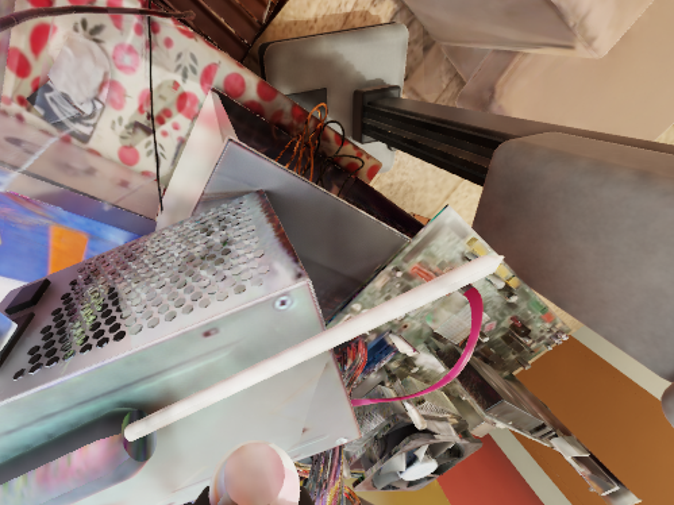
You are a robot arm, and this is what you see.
For the graphics card near (539, 424) and the dark grey computer case near (232, 151), whose distance to the camera is larger? Reply in plain English.
Seen from the camera, of the graphics card near (539, 424) and the dark grey computer case near (232, 151) the further one is the graphics card.

Is the gap between the camera and point (242, 373) smaller than 10 cm? Yes or no?
yes

Estimate the distance between the camera and point (268, 257). Reply in plain English.
The distance between the camera and point (268, 257) comes out to 10.2 cm.

distance camera point (670, 215)
Reply in plain English.
The estimated depth of point (670, 215) from the camera is 33.0 cm.

Let me know the depth of point (401, 266). Reply in plain English.
From the viewpoint of this photo, point (401, 266) is 21.4 cm away.

